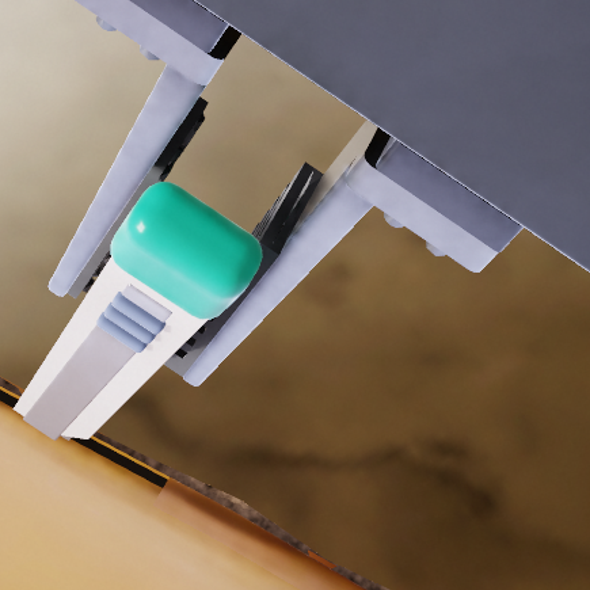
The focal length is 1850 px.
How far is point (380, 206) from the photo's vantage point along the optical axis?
0.286m

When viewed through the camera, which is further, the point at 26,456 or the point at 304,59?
the point at 26,456

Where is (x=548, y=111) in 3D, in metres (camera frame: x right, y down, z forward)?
(0.036, -0.026, 0.262)

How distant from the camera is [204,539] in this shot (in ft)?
1.389

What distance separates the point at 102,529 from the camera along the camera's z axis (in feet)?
1.385

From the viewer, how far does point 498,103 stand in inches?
10.39

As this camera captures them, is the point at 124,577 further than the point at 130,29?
Yes

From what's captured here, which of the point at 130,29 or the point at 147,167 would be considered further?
the point at 147,167

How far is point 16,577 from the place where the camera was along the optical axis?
415 millimetres

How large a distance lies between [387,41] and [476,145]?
0.021 metres

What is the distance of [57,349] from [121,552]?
0.077 m

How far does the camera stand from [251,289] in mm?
315

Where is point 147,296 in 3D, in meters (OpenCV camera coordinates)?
(-0.025, 0.000, 0.310)

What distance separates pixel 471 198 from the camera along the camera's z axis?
28.0cm

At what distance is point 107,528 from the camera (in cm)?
42.2

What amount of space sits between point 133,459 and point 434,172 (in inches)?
6.78

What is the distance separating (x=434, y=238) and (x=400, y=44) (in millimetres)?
36
